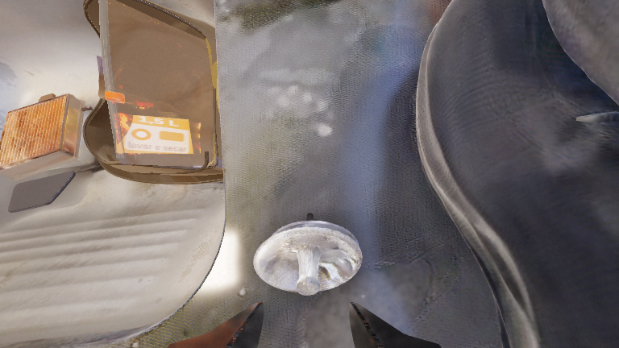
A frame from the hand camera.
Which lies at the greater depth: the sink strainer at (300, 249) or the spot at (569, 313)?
the sink strainer at (300, 249)
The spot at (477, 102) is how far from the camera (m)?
0.110 m
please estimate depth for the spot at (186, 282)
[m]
0.221 m
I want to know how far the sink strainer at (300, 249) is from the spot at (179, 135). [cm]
24.1 cm
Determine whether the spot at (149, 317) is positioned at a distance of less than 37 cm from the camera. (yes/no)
yes
